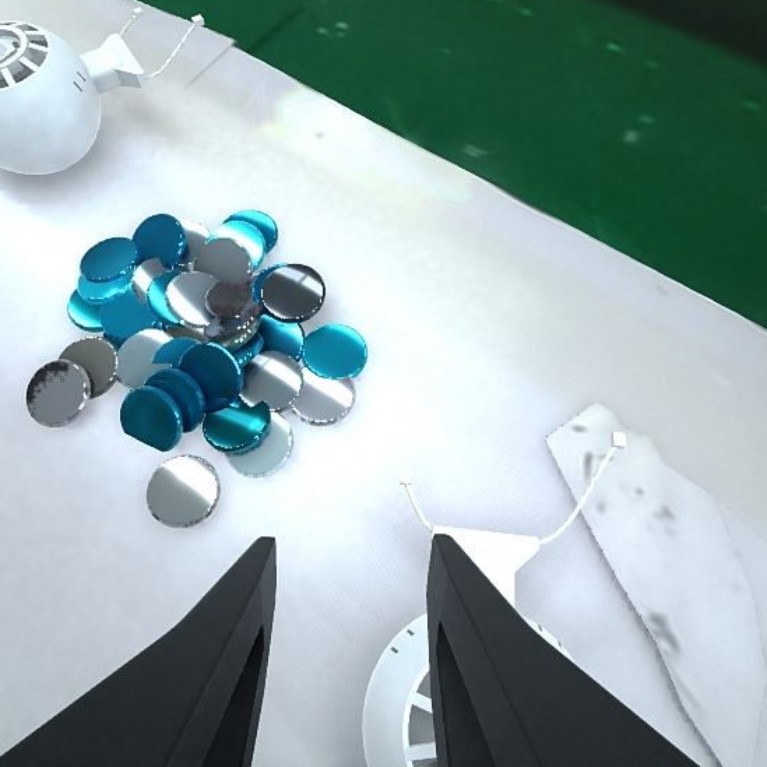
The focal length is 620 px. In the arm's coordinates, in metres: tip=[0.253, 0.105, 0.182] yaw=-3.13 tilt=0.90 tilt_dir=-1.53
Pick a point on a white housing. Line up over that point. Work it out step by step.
White housing: pixel (28, 125)
Spot straight below the gripper: (358, 612)
Offset right in the picture ≈ -0.147 m
Offset up in the picture ≈ 0.185 m
Picture right, in the arm's axes = (cos(yaw), sin(yaw)) = (cos(-3.13), sin(-3.13)) = (-1.000, -0.012)
Picture up, in the arm's axes = (-sin(yaw), cos(yaw)) = (0.012, -1.000)
Move = offset right × picture right + offset up × picture up = -0.147 × (-1.000, -0.012) + 0.185 × (0.012, -1.000) = (0.149, -0.183) m
New position = tip + move = (0.253, 0.105) + (0.149, -0.183) = (0.402, -0.078) m
Length of the move = √(0.149² + (-0.183)²) = 0.236 m
Lined up before the move (within 0.02 m)? 0.236 ≥ 0.02, so no
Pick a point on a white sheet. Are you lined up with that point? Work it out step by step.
White sheet: pixel (753, 664)
Spot straight below the gripper: (358, 612)
Offset right in the picture ≈ 0.131 m
Offset up in the picture ≈ -0.011 m
Picture right, in the arm's axes = (cos(yaw), sin(yaw)) = (cos(-3.13), sin(-3.13)) = (-1.000, -0.012)
Picture up, in the arm's axes = (-sin(yaw), cos(yaw)) = (0.012, -1.000)
Move = offset right × picture right + offset up × picture up = 0.131 × (-1.000, -0.012) + (-0.011) × (0.012, -1.000) = (-0.131, 0.009) m
New position = tip + move = (0.253, 0.105) + (-0.131, 0.009) = (0.122, 0.114) m
Length of the move = √((-0.131)² + 0.009²) = 0.131 m
Lined up (within 0.02 m)? 0.131 ≥ 0.02, so no
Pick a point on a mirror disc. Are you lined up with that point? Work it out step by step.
Mirror disc: pixel (331, 341)
Spot straight below the gripper: (358, 612)
Offset right in the picture ≈ -0.015 m
Offset up in the picture ≈ 0.104 m
Picture right, in the arm's axes = (cos(yaw), sin(yaw)) = (cos(-3.13), sin(-3.13)) = (-1.000, -0.012)
Picture up, in the arm's axes = (-sin(yaw), cos(yaw)) = (0.012, -1.000)
Move = offset right × picture right + offset up × picture up = -0.015 × (-1.000, -0.012) + 0.104 × (0.012, -1.000) = (0.016, -0.104) m
New position = tip + move = (0.253, 0.105) + (0.016, -0.104) = (0.269, 0.001) m
Length of the move = √(0.016² + (-0.104)²) = 0.105 m
Lined up (within 0.02 m)? 0.105 ≥ 0.02, so no
